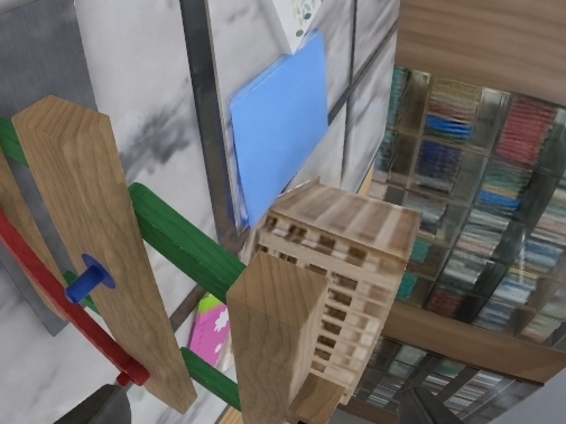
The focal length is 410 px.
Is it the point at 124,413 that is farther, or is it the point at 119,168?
the point at 119,168

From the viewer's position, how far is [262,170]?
61.6 centimetres

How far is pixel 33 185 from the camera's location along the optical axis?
258 mm

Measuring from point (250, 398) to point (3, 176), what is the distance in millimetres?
187

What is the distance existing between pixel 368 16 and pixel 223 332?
835 millimetres

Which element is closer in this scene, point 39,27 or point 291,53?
point 39,27

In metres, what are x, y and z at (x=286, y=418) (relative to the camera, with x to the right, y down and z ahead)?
(0.004, 0.091, 0.164)

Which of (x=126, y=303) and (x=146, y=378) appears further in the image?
(x=146, y=378)

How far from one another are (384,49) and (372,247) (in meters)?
0.882

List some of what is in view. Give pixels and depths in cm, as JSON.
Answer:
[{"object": "blue folder", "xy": [269, 110], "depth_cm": 57.2}]

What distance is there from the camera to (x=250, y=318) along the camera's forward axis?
0.375 ft

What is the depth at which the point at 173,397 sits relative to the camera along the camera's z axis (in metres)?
0.254

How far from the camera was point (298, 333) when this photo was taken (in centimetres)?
10.8

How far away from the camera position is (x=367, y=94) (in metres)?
1.205

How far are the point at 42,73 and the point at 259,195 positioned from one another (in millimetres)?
427

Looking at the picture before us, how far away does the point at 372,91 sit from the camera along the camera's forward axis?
4.169 feet

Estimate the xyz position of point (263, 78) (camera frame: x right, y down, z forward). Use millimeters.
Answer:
(-24, -179, 528)

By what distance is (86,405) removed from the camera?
76 millimetres
